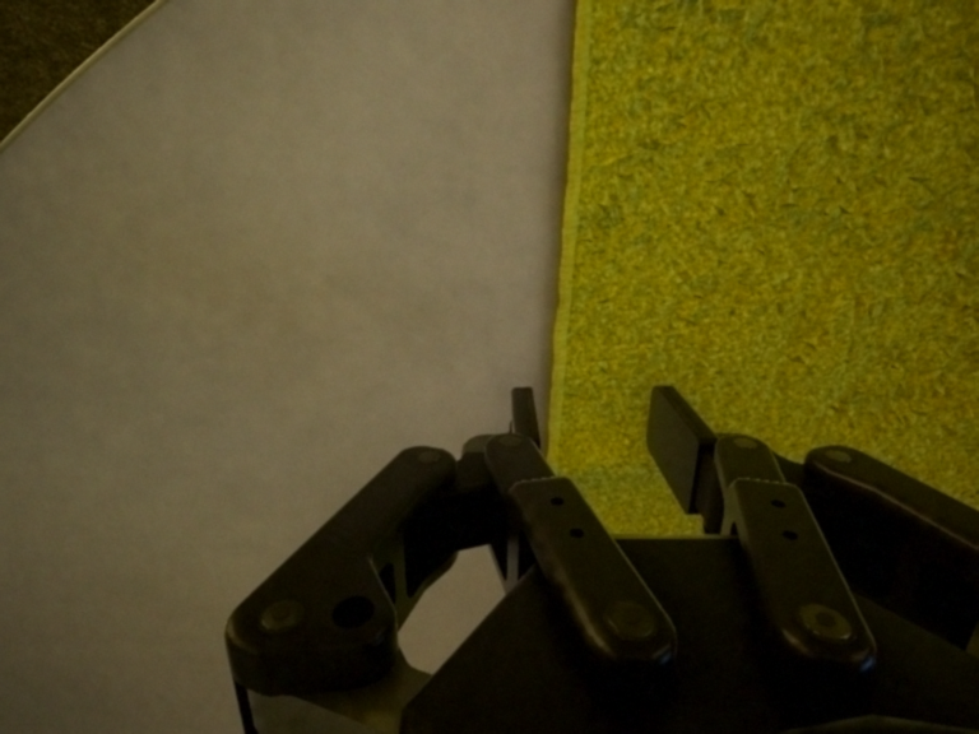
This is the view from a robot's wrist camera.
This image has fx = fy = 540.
Please find the distance between the spot at [233, 492] and the gripper's fingertips. Use mm.
about 149 mm
Break down the path from the hand to the spot at [310, 338] into its three gripper-frame parts. Use mm.
left 97 mm; up 14 mm; forward 33 mm
From the jaws, how far left or right is the spot at [128, 120]? Use mm.
left 147 mm
Please tell me how far I should go up or down in the gripper's frame to center on the spot at [128, 120]. Use mm.
up 86 mm
In the direction the gripper is pointing, how far off is the spot at [128, 120]? Use mm.
about 33 mm
